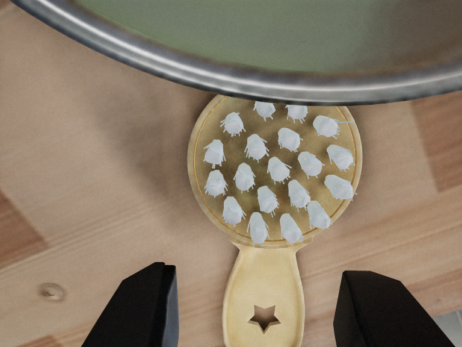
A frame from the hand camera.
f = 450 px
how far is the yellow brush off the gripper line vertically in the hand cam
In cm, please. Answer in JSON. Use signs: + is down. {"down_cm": -2.6}
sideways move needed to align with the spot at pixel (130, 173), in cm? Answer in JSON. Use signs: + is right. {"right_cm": -3.3}
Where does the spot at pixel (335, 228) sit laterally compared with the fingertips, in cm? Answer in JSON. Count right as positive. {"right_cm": 2.3}
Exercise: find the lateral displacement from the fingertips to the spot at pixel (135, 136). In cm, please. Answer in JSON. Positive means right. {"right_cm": -3.1}
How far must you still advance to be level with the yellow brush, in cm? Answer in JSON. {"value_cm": 0.6}
